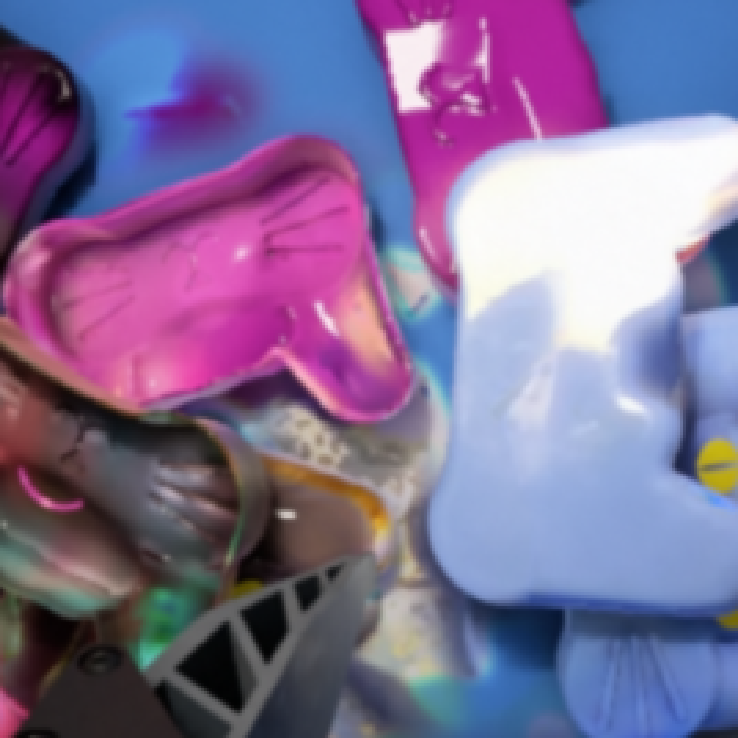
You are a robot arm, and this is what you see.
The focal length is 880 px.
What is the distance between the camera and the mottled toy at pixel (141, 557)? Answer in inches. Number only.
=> 9.0
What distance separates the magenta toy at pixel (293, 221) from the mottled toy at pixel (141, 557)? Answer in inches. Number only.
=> 4.2
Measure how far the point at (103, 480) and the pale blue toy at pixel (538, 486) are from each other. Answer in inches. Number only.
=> 4.7
